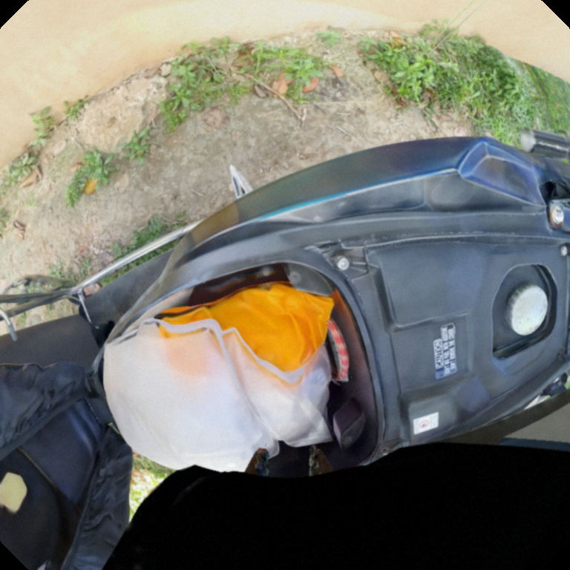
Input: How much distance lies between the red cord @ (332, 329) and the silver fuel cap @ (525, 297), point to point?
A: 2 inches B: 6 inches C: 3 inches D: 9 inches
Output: D
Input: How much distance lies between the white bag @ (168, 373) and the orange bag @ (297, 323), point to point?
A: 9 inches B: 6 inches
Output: B
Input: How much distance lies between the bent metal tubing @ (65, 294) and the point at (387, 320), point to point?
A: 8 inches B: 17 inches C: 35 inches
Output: C
